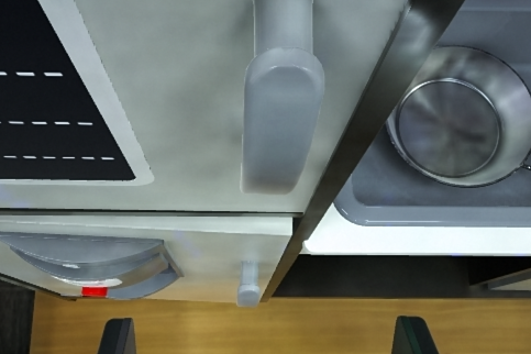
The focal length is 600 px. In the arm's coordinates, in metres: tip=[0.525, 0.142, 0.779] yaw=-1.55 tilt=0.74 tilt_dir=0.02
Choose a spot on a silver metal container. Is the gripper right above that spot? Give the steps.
Silver metal container: pixel (479, 102)
Going straight down, the gripper lands at: (240, 351)
Error right in the image ≈ 0.201 m
Error up in the image ≈ 0.204 m
Image right, in the arm's axes = (cos(yaw), sin(yaw)) = (cos(-1.55), sin(-1.55)) = (0.021, -1.000)
Image up, in the arm's axes = (-sin(yaw), cos(yaw)) = (1.000, 0.021)
Move = error right × image right + error up × image up = 0.201 × (0.021, -1.000) + 0.204 × (1.000, 0.021) = (0.208, -0.197) m
New position = tip + move = (0.525, 0.142) + (0.208, -0.197) = (0.733, -0.055) m
Distance to move = √(0.208² + (-0.197)²) = 0.286 m
Lined up (within 0.02 m)? 0.286 ≥ 0.02, so no
